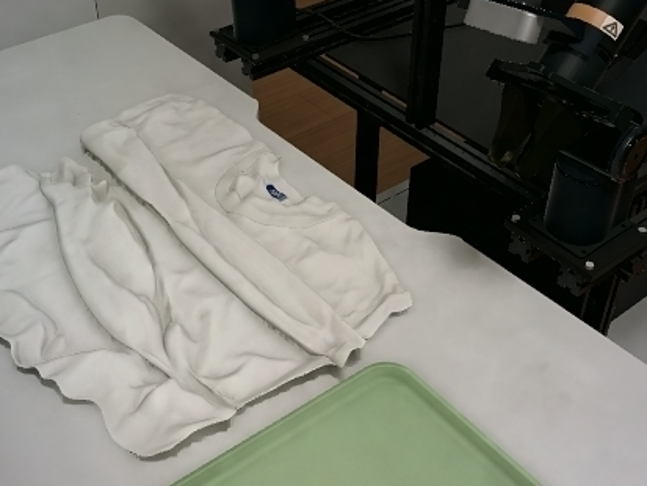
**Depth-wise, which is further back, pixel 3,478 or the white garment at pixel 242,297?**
the white garment at pixel 242,297

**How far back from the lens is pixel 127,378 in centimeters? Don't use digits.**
ninety centimetres

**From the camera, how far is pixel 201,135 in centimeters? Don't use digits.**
one hundred twenty-five centimetres

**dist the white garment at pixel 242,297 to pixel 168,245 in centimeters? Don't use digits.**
fourteen centimetres

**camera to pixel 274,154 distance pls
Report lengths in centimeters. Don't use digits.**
one hundred twenty-one centimetres

